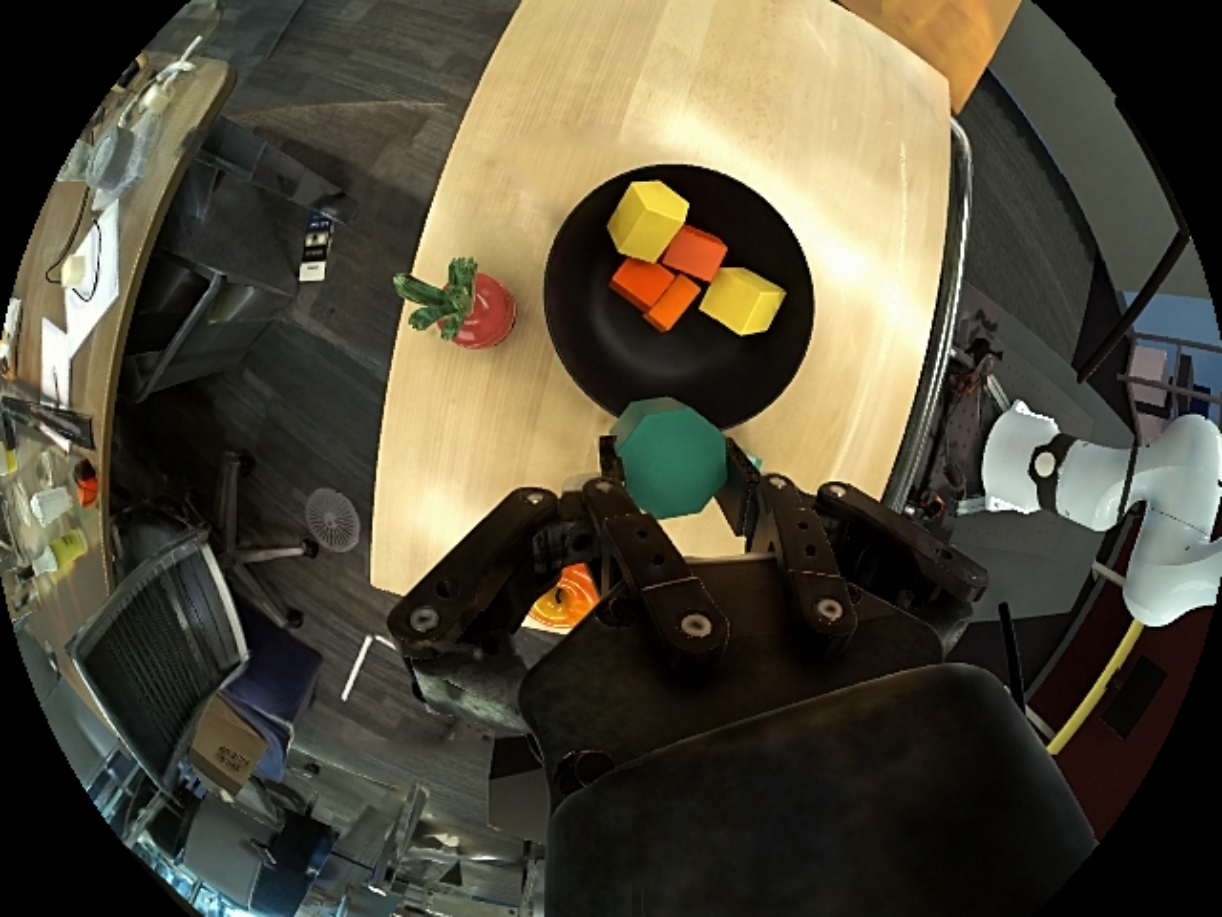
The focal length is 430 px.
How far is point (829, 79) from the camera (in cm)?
25.0
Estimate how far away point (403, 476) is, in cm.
31.6
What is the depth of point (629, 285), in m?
0.260
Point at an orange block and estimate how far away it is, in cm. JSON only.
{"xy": [657, 318], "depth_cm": 27.1}
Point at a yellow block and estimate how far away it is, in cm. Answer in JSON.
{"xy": [741, 306], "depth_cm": 25.6}
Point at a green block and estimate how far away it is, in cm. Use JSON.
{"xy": [663, 451], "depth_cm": 14.0}
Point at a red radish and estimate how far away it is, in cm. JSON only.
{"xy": [480, 321], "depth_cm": 24.2}
